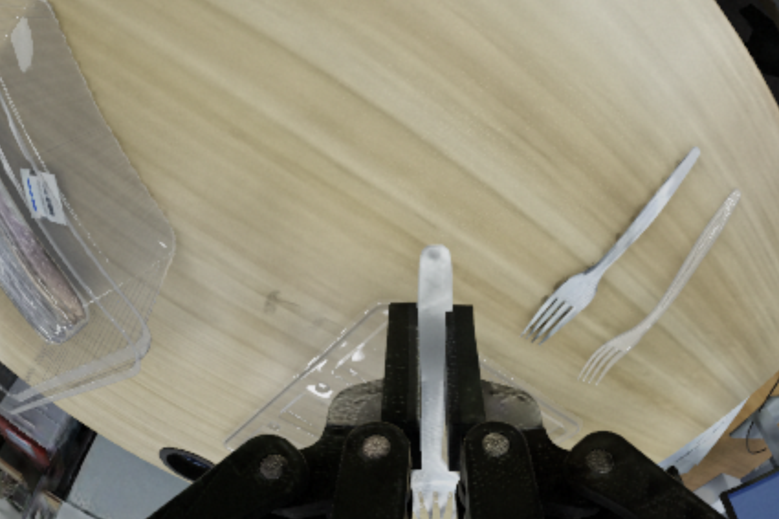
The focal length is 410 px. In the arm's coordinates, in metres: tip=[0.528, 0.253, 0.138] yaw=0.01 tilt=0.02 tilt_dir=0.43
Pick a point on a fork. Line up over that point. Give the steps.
Fork: pixel (585, 290)
Going straight down, the gripper lands at: (425, 180)
Error right in the image ~ 0.101 m
Error up in the image ~ -0.070 m
Image right, in the arm's axes = (cos(yaw), sin(yaw)) = (cos(0.01), sin(0.01)) = (1.000, 0.010)
Image up, in the arm's axes = (-sin(yaw), cos(yaw)) = (-0.010, 1.000)
Move = error right * image right + error up * image up = 0.101 * (1.000, 0.010) + (-0.070) * (-0.010, 1.000) = (0.102, -0.069) m
New position = tip + move = (0.528, 0.253) + (0.102, -0.069) = (0.630, 0.184) m
Distance to move = sqrt(0.102**2 + (-0.069)**2) = 0.123 m
Lined up before moving (within 0.02 m)? 0.123 >= 0.02, so no
